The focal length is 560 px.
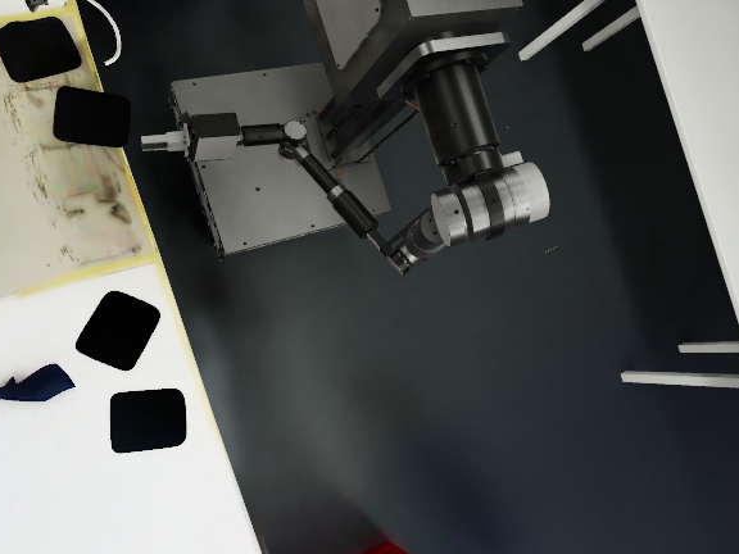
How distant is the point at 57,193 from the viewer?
3.536 feet

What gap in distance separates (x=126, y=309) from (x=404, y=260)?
558 millimetres

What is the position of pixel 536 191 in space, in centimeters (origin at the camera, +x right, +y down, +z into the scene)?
(23.1, -11.8, 77.1)

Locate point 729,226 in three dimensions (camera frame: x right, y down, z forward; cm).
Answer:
(116.8, -16.5, 180.4)

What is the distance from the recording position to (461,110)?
0.764 meters

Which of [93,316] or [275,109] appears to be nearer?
[93,316]

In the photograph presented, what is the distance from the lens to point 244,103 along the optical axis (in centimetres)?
163.8

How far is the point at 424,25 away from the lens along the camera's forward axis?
0.724 meters

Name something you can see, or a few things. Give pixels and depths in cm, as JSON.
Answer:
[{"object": "beige mat", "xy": [28, 221], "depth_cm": 105.4}, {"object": "dark fabric scrap", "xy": [45, 381], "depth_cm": 102.4}]

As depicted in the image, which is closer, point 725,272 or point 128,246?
point 128,246

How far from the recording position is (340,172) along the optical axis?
1.727m

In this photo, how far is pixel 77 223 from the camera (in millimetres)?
1084

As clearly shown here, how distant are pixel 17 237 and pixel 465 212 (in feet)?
2.699

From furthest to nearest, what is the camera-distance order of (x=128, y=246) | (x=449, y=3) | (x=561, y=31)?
(x=561, y=31), (x=128, y=246), (x=449, y=3)

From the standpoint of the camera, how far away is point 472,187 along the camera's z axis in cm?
77.4

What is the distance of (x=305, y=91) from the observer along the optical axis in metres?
1.717

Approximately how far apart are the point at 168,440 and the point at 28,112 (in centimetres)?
68.1

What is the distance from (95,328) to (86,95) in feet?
1.511
